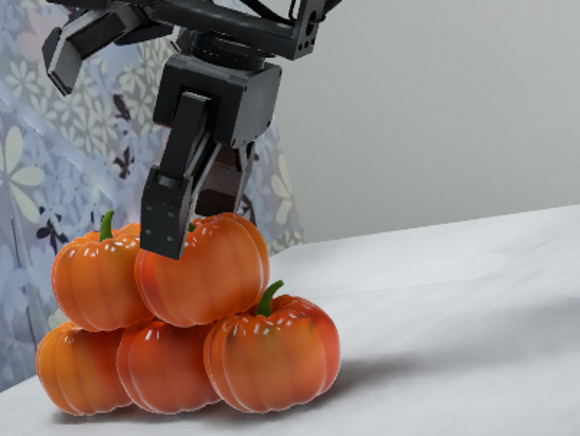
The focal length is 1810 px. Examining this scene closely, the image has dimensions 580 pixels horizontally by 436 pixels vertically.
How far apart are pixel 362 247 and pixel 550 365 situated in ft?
1.91

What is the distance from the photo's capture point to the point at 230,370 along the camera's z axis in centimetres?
112.1

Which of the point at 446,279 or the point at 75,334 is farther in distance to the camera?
the point at 446,279

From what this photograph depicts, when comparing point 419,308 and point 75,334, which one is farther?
point 419,308

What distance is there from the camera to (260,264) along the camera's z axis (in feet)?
3.79

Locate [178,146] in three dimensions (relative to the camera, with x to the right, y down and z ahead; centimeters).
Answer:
(-6.8, -4.3, 109.5)

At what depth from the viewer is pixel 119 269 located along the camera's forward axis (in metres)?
1.19

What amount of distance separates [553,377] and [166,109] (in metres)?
0.28

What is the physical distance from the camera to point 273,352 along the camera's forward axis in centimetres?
111.1

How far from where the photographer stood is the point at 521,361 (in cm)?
110.5

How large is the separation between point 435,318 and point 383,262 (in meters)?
0.27

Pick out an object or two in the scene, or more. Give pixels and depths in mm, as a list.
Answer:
- orange pumpkin (248, 367): 1116 mm

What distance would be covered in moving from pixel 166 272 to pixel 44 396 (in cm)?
26.5

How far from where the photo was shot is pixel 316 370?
1123 millimetres

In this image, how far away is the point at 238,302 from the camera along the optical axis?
114.8 cm

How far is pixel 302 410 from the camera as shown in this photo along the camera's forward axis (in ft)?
3.68

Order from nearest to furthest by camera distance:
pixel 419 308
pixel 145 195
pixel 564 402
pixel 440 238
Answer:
pixel 564 402 < pixel 145 195 < pixel 419 308 < pixel 440 238

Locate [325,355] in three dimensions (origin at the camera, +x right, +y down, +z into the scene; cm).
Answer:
(2.2, 8.5, 113.0)
